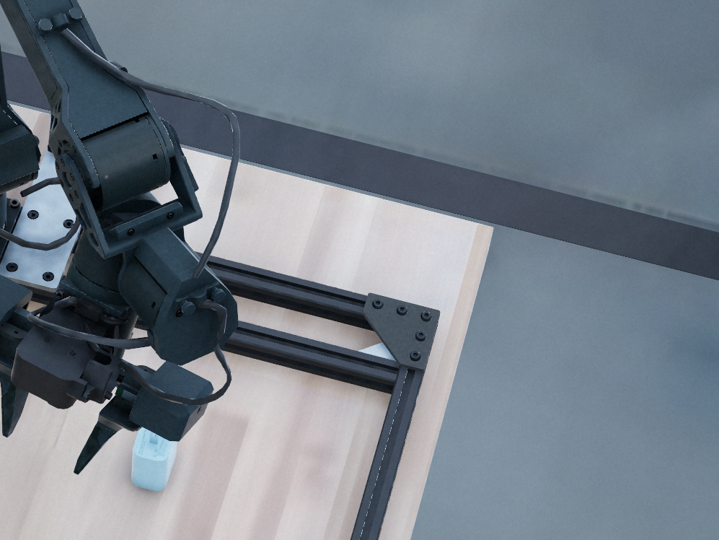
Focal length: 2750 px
The estimated depth of point (x=288, y=345) from the camera is 2.18 m.
In the depth comparison of point (x=37, y=465) and point (x=688, y=321), the closer one is point (x=37, y=465).
The range from the camera to point (x=539, y=249) is 3.24 m.
The real-world distance between point (x=206, y=26) and point (x=464, y=102) is approximately 0.33 m.
Measured from the camera, the closer of point (x=206, y=26) and point (x=65, y=33) is point (x=65, y=33).
In camera coordinates, point (x=464, y=102) has a depth of 3.36 m.
